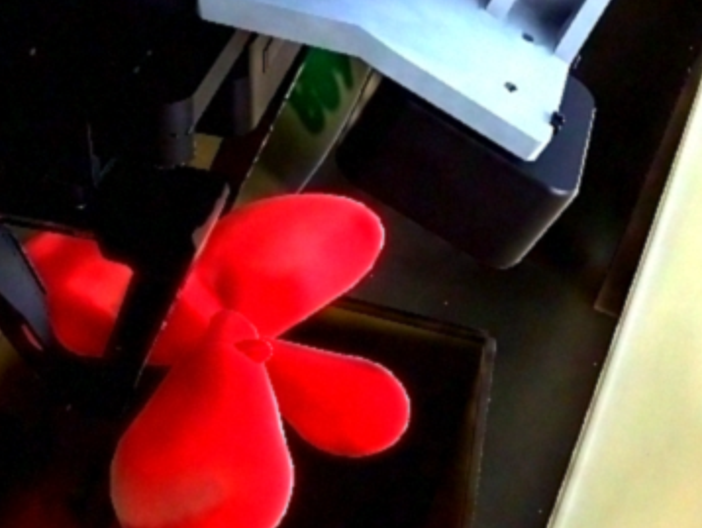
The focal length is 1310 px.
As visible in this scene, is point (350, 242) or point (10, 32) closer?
point (10, 32)

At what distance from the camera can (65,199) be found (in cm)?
24.0

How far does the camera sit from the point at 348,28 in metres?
0.229

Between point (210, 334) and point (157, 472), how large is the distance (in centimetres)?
4.6

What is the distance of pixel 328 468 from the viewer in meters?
1.031

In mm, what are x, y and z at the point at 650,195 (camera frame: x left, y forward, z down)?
(-372, 1616, -86)

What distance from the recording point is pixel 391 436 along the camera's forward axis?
298 millimetres

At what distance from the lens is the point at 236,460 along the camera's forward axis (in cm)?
25.8

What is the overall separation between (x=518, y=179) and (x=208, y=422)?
0.081 metres

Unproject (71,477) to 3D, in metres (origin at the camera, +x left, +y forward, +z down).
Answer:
(0.229, 1.088, 0.176)

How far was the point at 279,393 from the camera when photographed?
0.295m

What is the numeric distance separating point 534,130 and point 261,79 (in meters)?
0.059

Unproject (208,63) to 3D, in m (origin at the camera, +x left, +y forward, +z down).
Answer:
(0.025, 0.232, -0.035)

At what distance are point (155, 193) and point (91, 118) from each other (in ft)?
0.080

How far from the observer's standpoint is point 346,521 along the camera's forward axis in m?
1.066

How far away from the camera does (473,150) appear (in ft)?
0.772

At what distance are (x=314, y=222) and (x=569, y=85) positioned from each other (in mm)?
80

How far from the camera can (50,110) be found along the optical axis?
0.746ft

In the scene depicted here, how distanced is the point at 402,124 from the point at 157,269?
0.186 ft
